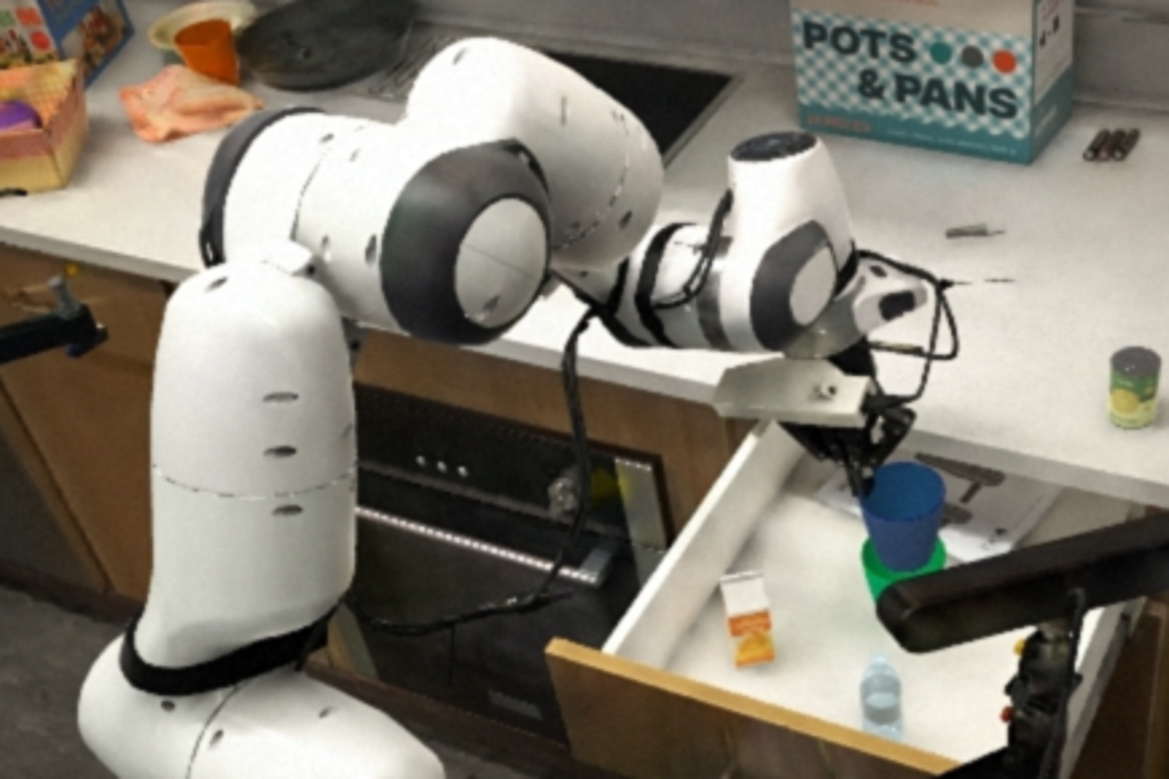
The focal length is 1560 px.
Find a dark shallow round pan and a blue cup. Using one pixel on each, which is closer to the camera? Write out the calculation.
Dark shallow round pan: at (348, 55), depth ≈ 217.6 cm
Blue cup: at (898, 541), depth ≈ 138.8 cm
Compare the depths: 138.8 < 217.6
Closer to the camera: blue cup
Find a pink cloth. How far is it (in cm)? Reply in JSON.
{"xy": [159, 119], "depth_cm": 208.4}
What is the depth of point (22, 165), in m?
1.97
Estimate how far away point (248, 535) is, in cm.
82.4
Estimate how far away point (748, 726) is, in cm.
128.8
